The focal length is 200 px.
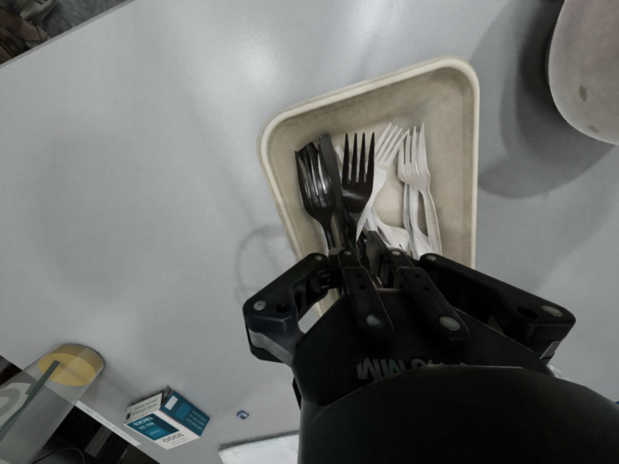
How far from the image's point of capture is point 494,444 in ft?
0.089

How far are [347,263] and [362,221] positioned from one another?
0.276 feet

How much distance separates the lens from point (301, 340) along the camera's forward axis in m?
0.073

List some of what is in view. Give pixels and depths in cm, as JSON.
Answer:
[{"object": "white plastic fork", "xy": [379, 175], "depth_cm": 18.6}, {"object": "black plastic fork", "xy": [354, 199], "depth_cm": 18.2}, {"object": "teal white box", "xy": [188, 423], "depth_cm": 29.3}]

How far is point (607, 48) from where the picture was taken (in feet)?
0.352

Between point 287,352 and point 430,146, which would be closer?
point 287,352

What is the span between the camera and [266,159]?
0.132 meters

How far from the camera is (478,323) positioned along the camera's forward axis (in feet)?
0.250

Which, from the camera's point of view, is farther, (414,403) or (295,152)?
(295,152)

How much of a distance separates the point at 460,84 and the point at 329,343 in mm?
174

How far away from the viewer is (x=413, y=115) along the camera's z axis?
165mm

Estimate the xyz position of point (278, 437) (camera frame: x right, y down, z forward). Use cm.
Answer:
(-5.4, 35.6, 34.2)

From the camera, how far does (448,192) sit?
0.553 feet

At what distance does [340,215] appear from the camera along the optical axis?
7.32 inches

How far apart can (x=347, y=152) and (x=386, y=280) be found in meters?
0.105

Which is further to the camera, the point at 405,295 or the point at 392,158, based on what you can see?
the point at 392,158

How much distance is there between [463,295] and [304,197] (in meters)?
0.123

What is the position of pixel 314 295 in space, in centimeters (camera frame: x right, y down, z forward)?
(0.3, 3.9, 12.2)
